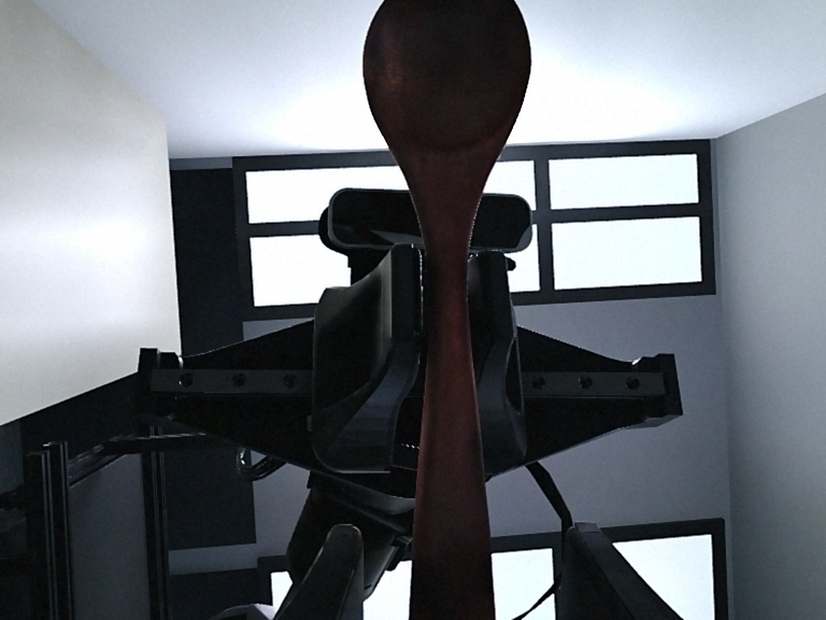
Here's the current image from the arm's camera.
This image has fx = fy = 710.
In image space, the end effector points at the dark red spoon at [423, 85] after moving up.
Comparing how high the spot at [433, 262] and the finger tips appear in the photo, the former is higher.
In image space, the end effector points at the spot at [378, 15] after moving up.
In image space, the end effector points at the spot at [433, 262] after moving up.
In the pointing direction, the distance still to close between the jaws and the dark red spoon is 86 mm.
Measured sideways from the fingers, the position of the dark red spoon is 6 mm left.
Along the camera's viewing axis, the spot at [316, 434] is 195 mm out.
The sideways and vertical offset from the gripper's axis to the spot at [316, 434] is 35 mm left and 14 mm down.
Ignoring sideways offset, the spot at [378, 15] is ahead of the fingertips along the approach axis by 90 mm.
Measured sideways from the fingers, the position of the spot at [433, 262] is 4 mm left.
